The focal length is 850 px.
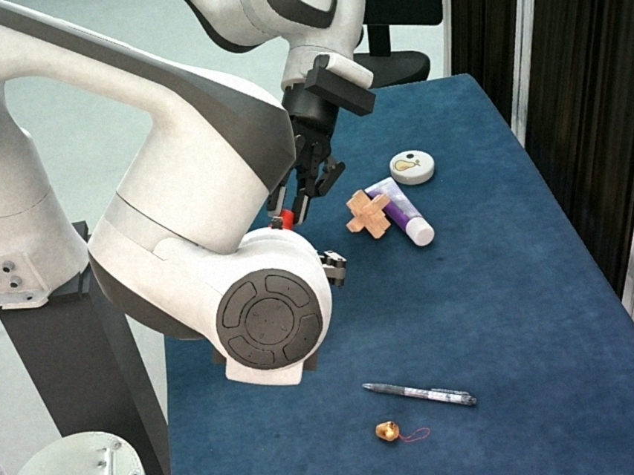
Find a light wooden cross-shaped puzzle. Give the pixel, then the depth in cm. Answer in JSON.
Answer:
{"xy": [372, 212], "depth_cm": 124.0}

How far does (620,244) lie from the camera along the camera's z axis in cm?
149.7

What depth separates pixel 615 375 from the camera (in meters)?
1.03

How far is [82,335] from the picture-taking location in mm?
1325

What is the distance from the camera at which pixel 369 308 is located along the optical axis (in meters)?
1.17

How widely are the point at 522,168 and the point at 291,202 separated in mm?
377

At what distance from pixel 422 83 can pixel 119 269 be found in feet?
3.70

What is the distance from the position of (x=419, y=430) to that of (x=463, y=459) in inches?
2.50

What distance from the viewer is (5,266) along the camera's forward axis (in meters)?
1.21

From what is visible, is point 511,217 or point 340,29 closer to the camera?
point 340,29

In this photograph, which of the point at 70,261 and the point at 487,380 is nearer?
the point at 487,380

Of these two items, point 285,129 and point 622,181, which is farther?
point 622,181

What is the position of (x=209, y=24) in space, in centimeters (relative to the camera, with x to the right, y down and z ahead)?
(-14.2, -28.2, 111.9)

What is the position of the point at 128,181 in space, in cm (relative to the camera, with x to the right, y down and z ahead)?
(-13.0, -3.9, 58.6)

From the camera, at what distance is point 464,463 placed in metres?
0.97

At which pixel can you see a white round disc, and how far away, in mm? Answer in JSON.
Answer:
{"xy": [419, 168], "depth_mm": 1371}

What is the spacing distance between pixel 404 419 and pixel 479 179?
0.49 meters

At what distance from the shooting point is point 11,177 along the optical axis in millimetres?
1148

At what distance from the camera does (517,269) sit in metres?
1.19
